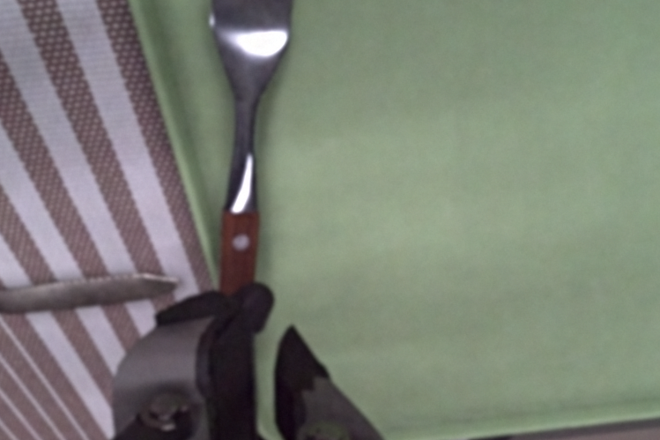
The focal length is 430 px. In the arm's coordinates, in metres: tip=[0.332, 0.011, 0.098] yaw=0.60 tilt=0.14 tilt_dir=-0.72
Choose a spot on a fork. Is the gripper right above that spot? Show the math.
Fork: pixel (251, 51)
Where the gripper would land: (274, 268)
Offset right in the image ~ -0.005 m
Offset up in the image ~ 0.081 m
Image right, in the arm's axes = (cos(yaw), sin(yaw)) = (cos(0.60), sin(0.60)) = (0.825, 0.565)
Image up, in the arm's axes = (-sin(yaw), cos(yaw)) = (-0.565, 0.825)
Move = offset right * image right + offset up * image up = -0.005 * (0.825, 0.565) + 0.081 * (-0.565, 0.825) = (-0.050, 0.064) m
Goal = tip + move = (0.332, 0.011) + (-0.050, 0.064) = (0.282, 0.075) m
Length of the move = sqrt((-0.050)**2 + 0.064**2) = 0.081 m
Lined up (within 0.02 m)? 0.081 >= 0.02, so no
